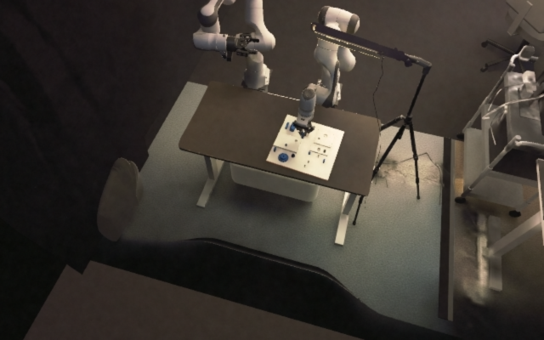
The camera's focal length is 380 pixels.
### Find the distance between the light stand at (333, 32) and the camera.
Around 1.73 m

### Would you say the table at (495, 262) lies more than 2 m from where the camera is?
Yes

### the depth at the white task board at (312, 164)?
Around 2.26 m

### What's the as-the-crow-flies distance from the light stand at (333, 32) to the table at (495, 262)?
Around 2.18 m

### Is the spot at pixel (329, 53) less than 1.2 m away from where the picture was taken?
No

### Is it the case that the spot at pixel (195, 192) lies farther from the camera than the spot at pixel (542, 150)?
Yes

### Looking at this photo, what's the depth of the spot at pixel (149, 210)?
Around 3.01 m

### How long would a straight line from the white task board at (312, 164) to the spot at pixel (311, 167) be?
Around 0.02 m

